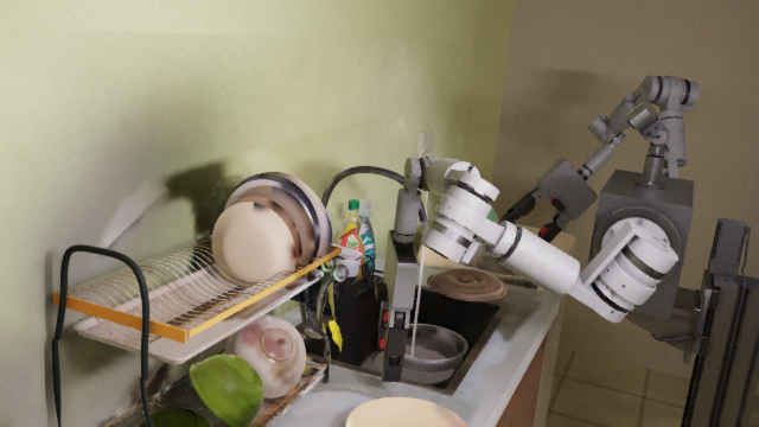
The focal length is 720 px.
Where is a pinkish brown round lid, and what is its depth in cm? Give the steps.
Pixel: (476, 290)
Endpoints: (428, 284), (506, 284)
Size in pixels = 506 - 428 = 78 px
True size ≈ 25.8 cm
Depth = focal length × true size / size in pixels = 720 × 25.8 / 78 = 238.2 cm
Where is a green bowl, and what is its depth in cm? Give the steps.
Pixel: (233, 377)
Endpoints: (203, 360), (257, 414)
Size in pixels = √((257 - 203)² + (414 - 360)²) = 76 px
True size ≈ 14.2 cm
Depth = focal length × true size / size in pixels = 720 × 14.2 / 76 = 134.5 cm
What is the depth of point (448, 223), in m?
1.18
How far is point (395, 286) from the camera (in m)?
1.46
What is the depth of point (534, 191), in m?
2.27
